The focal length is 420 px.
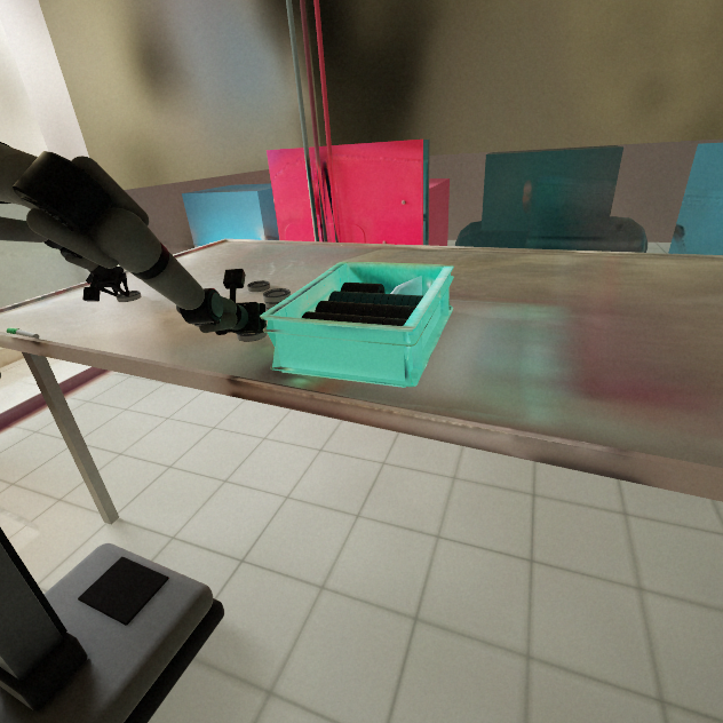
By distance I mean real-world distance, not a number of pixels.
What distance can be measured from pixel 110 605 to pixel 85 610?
0.07 metres

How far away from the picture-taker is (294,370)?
84.8cm

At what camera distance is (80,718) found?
0.94 meters

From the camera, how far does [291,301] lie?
2.908 feet

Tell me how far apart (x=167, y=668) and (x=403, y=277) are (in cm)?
119.7

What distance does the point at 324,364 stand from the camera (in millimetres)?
825

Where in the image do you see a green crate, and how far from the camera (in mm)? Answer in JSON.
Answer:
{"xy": [413, 343], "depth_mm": 731}

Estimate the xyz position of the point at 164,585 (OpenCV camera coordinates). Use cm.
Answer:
(-57.3, 64.9, 122.2)

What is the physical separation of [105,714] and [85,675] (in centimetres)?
11.9

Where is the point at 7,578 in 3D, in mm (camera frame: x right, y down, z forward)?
(-743, 454, 884)

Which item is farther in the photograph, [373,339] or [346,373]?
[346,373]

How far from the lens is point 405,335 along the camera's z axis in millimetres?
734

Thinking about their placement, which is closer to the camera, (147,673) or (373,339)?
(373,339)

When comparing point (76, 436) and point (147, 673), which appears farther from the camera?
point (76, 436)

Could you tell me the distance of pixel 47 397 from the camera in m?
1.42

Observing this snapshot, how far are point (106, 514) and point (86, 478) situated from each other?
7.19 inches

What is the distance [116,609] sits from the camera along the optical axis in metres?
1.16

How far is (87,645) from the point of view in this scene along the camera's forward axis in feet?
3.55
